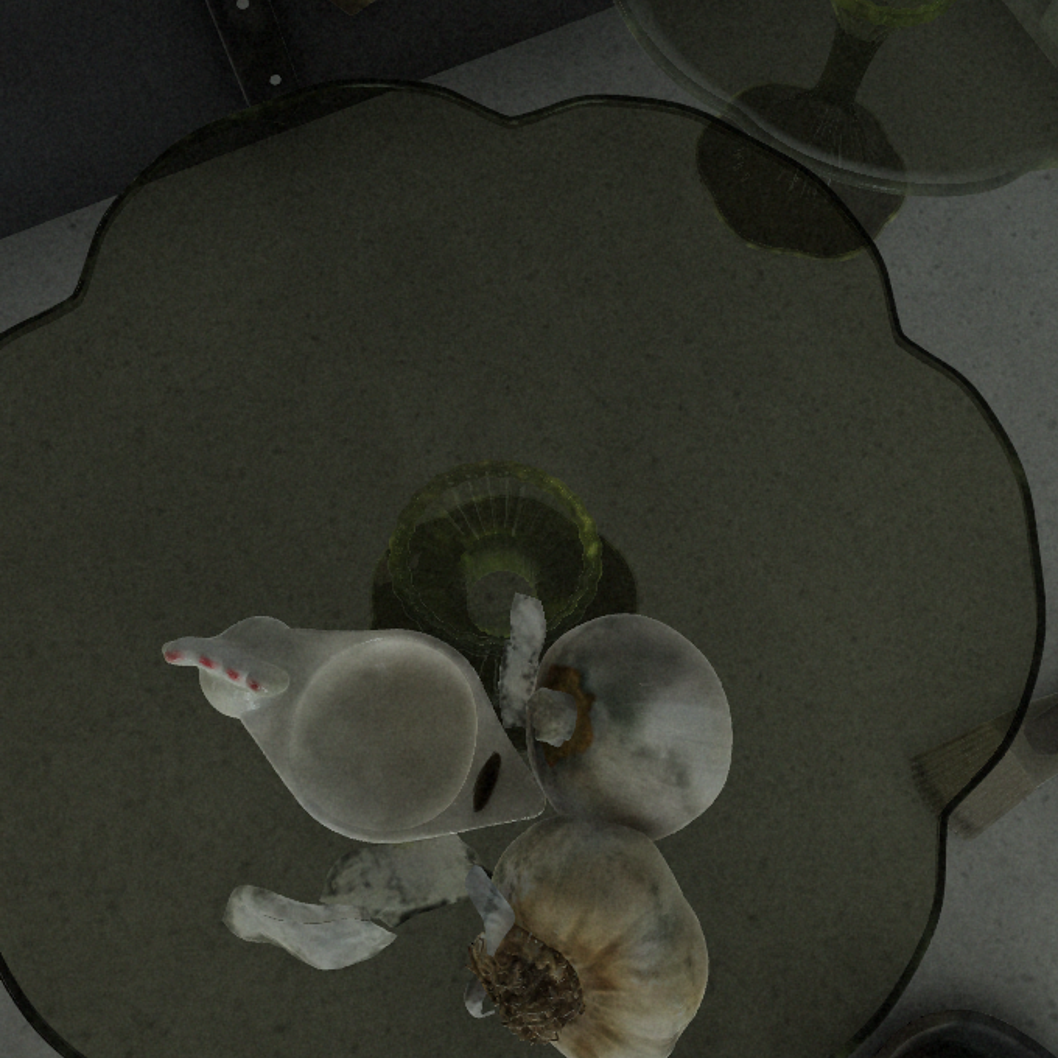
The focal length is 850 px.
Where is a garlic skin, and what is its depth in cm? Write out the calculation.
Location: (402, 886)
Edges: (344, 854), (375, 955)
Size in pixels = sqrt((375 - 344)**2 + (955 - 854)**2) = 106 px
Physical size ~ 2.6 cm
Distance = focal length * physical size / size in pixels = 850 * 2.6 / 106 = 20.8 cm
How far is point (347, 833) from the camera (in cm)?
18.6
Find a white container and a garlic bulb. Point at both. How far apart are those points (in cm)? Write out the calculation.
White container: at (389, 763), depth ~ 21.1 cm
Garlic bulb: at (585, 943), depth ~ 17.5 cm
Difference across the image ~ 5.7 cm
Depth difference = 21.1 - 17.5 = 3.6 cm
Total distance = sqrt(difference across the image**2 + depth difference**2) = sqrt(5.7**2 + 3.6**2) = 6.7 cm
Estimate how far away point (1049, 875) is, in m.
0.340
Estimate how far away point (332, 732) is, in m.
0.204
